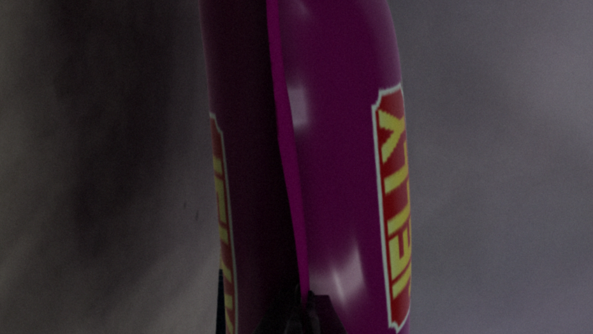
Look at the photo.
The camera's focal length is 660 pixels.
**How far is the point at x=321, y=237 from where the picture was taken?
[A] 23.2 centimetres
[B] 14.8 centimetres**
[B] 14.8 centimetres

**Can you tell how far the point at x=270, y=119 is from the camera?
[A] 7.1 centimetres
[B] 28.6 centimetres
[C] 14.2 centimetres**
[C] 14.2 centimetres

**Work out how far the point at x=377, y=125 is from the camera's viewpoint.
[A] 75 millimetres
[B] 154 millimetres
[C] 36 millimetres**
[B] 154 millimetres

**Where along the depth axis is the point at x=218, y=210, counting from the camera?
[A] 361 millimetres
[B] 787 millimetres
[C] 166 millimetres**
[C] 166 millimetres

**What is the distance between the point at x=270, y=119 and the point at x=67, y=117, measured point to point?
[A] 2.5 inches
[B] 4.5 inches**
[A] 2.5 inches

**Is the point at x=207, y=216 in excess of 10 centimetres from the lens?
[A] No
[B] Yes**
[B] Yes

